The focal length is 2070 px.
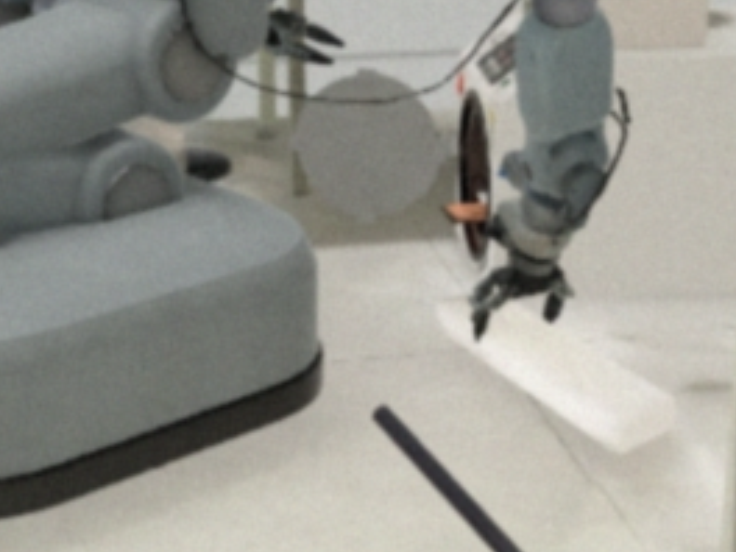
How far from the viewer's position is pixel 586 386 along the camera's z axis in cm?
242.1

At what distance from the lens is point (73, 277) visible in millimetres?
2245

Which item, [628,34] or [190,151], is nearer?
[628,34]

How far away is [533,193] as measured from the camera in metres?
2.458

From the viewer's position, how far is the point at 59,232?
2.370 metres

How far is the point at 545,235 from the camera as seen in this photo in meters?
2.469

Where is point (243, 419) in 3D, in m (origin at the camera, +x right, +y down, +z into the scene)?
(-0.140, 0.163, 2.366)

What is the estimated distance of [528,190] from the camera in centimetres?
246.0

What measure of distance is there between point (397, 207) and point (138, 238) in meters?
0.819

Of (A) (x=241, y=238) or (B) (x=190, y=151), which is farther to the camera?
(B) (x=190, y=151)

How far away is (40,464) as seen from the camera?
218.5cm

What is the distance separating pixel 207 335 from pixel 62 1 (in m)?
0.478

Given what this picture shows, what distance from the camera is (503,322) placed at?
2633 millimetres

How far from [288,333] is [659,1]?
777mm

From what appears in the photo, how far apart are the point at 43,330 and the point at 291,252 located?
34.7cm

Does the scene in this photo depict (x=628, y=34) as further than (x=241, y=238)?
Yes

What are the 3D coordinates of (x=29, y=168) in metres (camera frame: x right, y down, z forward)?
(-0.375, -0.119, 2.332)
